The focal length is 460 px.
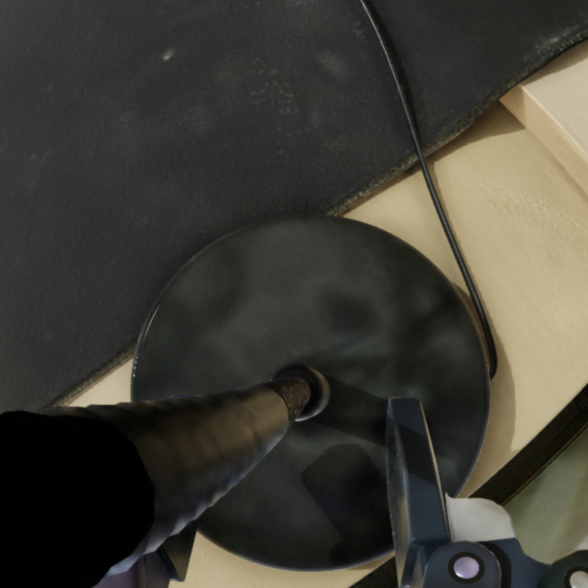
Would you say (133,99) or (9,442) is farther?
(133,99)

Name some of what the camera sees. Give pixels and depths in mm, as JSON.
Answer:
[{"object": "black reading light", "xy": [268, 470], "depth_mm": 138}]

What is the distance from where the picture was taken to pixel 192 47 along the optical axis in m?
0.205

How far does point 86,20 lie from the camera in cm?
22.0

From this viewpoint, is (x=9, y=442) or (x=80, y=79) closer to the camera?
(x=9, y=442)

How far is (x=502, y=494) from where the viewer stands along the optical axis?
32.74 inches

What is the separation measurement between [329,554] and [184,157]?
0.164 meters

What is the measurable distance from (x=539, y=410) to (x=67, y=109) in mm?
256

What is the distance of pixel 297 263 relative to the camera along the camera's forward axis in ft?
0.498

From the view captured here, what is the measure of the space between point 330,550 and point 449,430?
5.4 cm

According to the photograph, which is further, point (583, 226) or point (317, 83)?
point (317, 83)

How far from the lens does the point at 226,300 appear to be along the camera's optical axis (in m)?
0.151

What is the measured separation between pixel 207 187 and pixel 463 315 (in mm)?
113

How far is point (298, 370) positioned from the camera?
103 millimetres

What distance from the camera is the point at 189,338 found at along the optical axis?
14.9cm

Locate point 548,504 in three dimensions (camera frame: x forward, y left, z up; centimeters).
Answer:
(65.9, -43.5, -36.8)

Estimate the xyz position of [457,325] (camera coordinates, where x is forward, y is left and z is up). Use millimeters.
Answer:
(143, -53, -10)

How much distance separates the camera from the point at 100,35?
0.215 m
